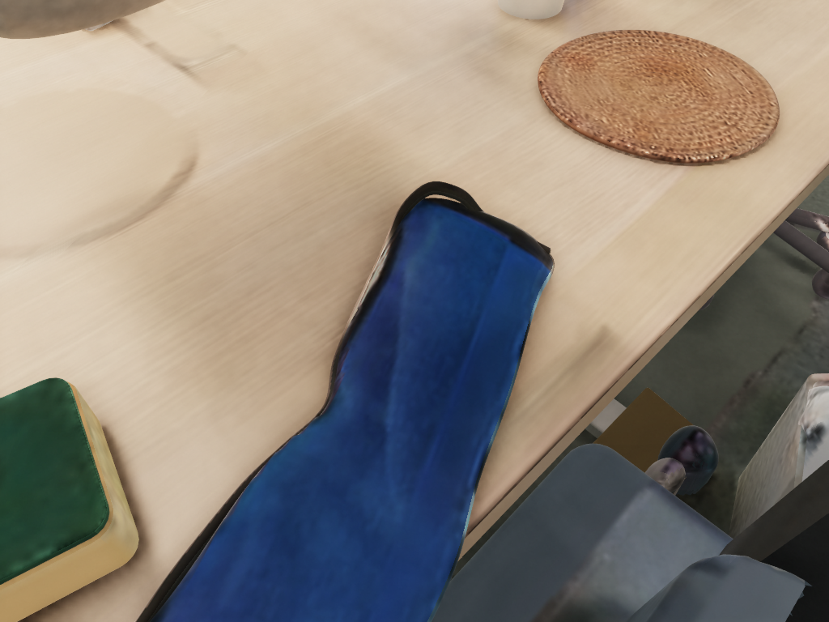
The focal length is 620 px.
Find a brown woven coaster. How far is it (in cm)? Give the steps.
Position in the image: (656, 92)
Edges: (540, 65), (777, 124)
Size in pixels = sqrt((777 - 540)^2 + (124 - 65)^2) = 244 px
True size: about 15.6 cm
Distance = focal length * true size / size in pixels = 620 * 15.6 / 244 = 39.6 cm
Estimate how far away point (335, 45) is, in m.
0.455
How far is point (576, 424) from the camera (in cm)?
26.3
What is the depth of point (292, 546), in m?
0.213
